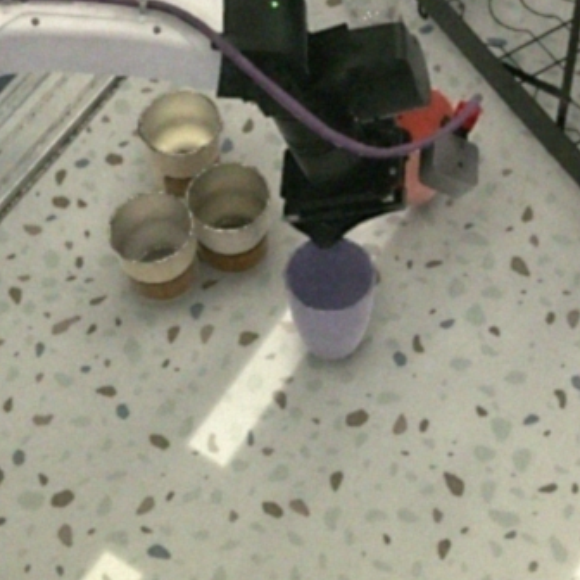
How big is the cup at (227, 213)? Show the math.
Actual span ≈ 10.5 cm
Edge pixels: (227, 162), (227, 274)
Apparent span = 274 − 162 = 112 px
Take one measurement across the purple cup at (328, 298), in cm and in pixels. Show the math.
Actual span ≈ 7.1 cm
Edge pixels: (288, 298), (372, 298)
Apparent span = 372 − 288 = 84 px
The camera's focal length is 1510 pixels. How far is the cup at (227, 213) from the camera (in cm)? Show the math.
Distance = focal length × actual span ÷ apparent span = 1510 × 10.5 ÷ 112 = 141.6 cm
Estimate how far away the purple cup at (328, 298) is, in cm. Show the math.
Distance = focal length × actual span ÷ apparent span = 1510 × 7.1 ÷ 84 = 127.6 cm
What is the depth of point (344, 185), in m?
1.20
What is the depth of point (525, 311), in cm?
137.8
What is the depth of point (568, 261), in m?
1.40
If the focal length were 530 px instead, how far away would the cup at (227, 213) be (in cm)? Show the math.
Distance = focal length × actual span ÷ apparent span = 530 × 10.5 ÷ 112 = 49.7 cm
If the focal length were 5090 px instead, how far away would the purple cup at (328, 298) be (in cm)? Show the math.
Distance = focal length × actual span ÷ apparent span = 5090 × 7.1 ÷ 84 = 430.2 cm
